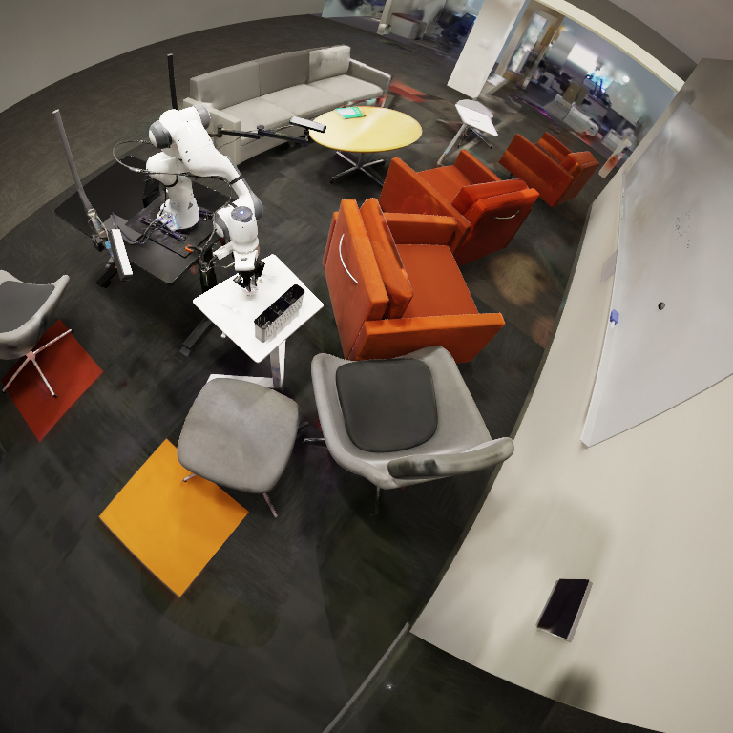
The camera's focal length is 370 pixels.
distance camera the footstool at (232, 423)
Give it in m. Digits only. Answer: 1.57
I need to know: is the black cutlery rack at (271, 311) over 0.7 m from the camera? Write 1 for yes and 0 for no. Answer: 1
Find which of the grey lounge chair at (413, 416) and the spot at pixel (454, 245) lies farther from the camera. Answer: spot at pixel (454, 245)
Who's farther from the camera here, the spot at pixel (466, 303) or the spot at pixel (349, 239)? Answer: spot at pixel (466, 303)
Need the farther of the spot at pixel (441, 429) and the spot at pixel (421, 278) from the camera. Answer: spot at pixel (421, 278)
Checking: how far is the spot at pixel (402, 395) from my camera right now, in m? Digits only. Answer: 1.81
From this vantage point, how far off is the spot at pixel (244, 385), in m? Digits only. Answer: 1.67
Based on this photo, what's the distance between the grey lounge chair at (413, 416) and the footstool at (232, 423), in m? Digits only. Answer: 0.85
